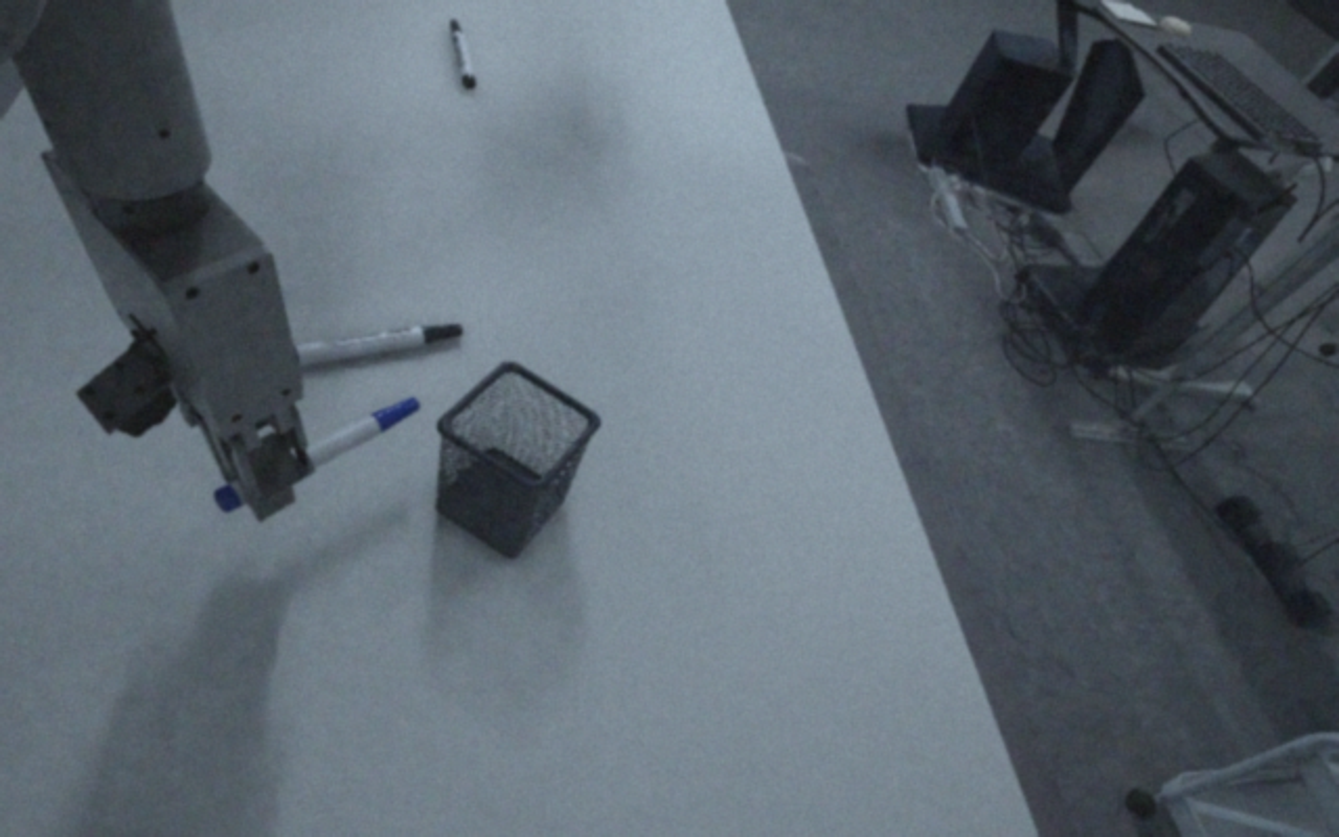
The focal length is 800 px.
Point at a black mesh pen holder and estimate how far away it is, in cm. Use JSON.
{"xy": [496, 469], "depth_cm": 47.8}
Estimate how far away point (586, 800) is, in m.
0.465
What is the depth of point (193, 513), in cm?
50.2
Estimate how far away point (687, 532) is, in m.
0.605
